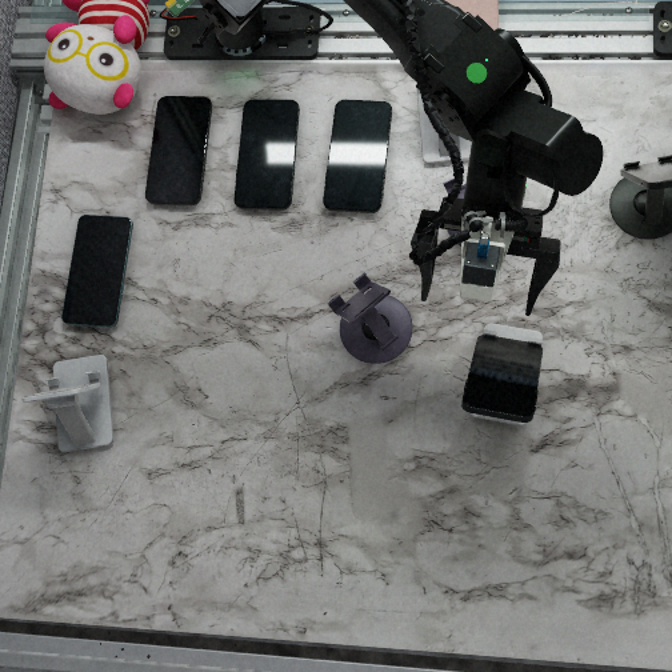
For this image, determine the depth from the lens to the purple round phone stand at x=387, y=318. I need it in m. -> 1.27 metres
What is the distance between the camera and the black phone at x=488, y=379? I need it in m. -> 1.11 metres
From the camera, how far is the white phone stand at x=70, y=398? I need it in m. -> 1.21 metres
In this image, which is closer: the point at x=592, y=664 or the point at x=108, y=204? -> the point at x=592, y=664
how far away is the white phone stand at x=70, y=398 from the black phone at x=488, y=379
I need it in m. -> 0.46 metres
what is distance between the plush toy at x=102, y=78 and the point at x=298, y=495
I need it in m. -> 0.56 metres
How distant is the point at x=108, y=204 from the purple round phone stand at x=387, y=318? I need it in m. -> 0.38 metres
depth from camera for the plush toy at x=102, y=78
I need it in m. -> 1.31 metres
